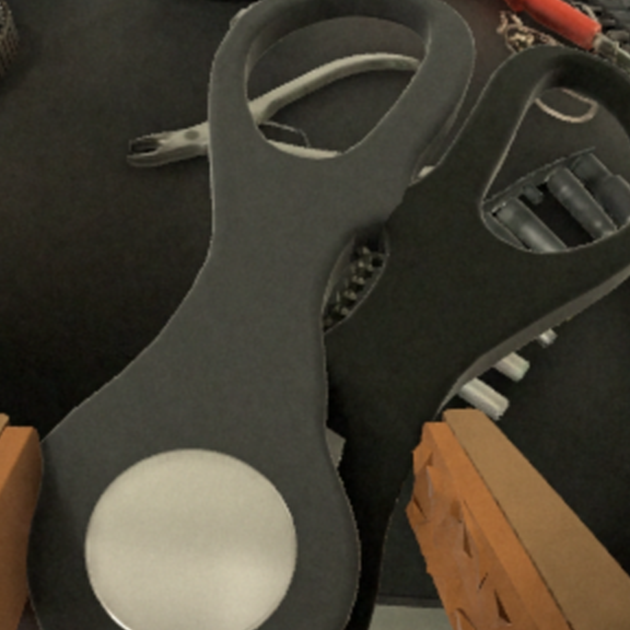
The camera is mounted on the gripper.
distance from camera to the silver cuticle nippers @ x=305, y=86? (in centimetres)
Around 22.4cm.

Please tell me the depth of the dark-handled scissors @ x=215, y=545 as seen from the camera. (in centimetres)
Around 5.4cm.

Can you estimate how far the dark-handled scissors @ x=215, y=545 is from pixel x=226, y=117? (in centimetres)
Around 6.2cm.

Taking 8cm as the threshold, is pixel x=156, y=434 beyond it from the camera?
No.

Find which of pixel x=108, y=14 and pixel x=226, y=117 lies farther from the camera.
Pixel x=108, y=14.

